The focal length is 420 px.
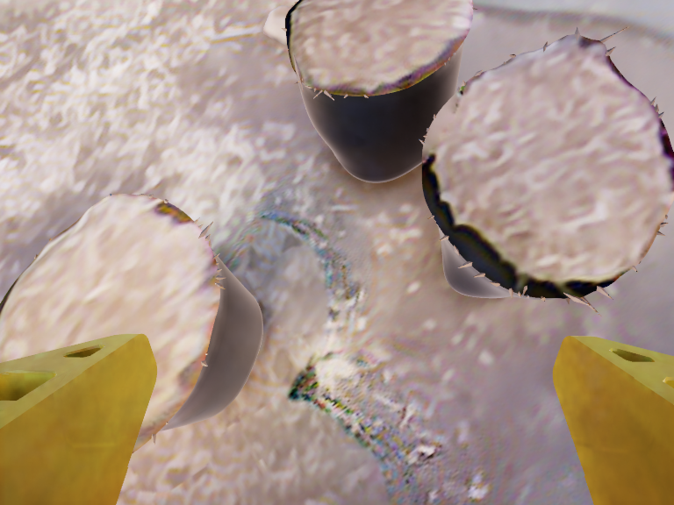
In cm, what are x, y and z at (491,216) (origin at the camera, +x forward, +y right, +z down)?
(16.4, 6.1, -1.4)

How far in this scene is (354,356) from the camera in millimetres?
262

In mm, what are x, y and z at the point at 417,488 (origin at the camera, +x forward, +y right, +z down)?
(241, 46, 136)

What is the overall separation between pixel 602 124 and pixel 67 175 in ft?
1.08

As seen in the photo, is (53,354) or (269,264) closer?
(53,354)

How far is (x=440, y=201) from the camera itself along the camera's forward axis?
0.17m

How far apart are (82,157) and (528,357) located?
33.6 cm

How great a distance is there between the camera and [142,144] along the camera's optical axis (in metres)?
0.31

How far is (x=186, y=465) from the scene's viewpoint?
0.800 ft

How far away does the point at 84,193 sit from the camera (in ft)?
0.98

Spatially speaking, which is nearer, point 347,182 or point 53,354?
point 53,354

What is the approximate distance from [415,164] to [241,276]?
0.443 ft

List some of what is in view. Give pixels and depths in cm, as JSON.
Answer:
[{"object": "filled black container", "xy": [508, 206], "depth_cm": 16.3}]

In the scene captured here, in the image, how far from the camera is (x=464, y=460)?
24.4cm

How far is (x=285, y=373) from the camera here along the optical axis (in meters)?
0.26

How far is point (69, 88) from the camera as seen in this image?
1.062 ft

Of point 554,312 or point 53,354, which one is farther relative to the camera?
point 554,312

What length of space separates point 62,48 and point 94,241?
0.25m
